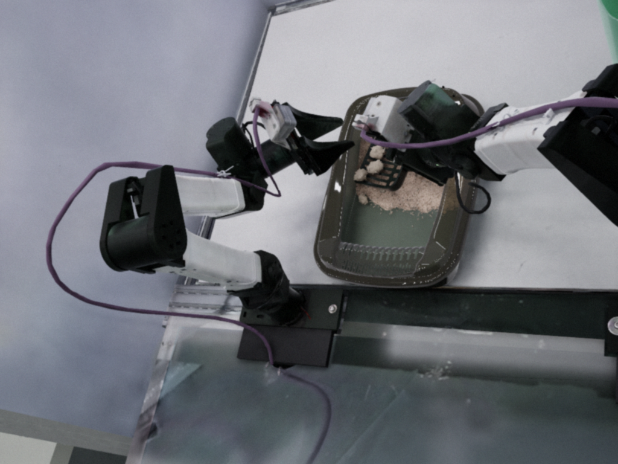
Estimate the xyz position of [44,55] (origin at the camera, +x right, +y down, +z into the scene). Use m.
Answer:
(-0.441, -0.294, 1.001)

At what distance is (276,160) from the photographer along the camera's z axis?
1.011m

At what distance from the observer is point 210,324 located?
1157mm

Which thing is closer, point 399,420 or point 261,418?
point 399,420

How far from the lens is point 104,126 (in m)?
1.104

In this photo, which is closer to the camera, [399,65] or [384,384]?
[384,384]

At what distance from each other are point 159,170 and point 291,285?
0.428 meters

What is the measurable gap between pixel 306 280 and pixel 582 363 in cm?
47.8

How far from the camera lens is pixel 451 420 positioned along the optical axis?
0.861 metres

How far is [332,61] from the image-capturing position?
1.314m

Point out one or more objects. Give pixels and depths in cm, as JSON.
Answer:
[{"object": "black slotted litter scoop", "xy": [401, 177], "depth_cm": 101.4}]

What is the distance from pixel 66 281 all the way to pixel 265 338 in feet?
1.178

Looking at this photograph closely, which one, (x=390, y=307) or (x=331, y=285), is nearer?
(x=390, y=307)

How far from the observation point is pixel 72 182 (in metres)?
1.048

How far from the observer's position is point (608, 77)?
48.1cm

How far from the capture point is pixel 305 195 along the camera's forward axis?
118.6 centimetres

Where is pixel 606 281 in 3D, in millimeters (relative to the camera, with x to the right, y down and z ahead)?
(418, 70, 843)

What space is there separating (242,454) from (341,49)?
0.854 m
